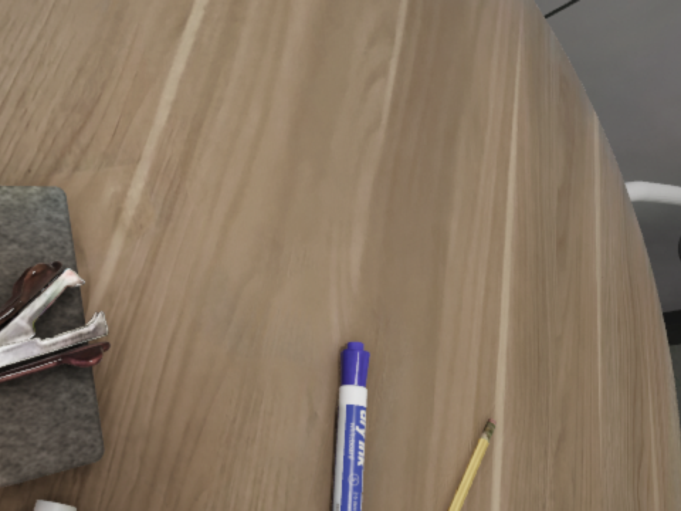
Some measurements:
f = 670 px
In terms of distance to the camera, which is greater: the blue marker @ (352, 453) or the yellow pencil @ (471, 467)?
The yellow pencil
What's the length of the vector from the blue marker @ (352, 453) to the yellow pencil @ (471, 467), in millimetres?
132 mm
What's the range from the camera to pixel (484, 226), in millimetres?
601 mm
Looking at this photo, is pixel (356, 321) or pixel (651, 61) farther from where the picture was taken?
Pixel (651, 61)
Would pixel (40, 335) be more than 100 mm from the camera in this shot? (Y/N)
Y
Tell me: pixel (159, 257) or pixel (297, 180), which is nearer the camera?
Pixel (159, 257)
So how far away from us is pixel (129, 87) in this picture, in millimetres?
380 mm
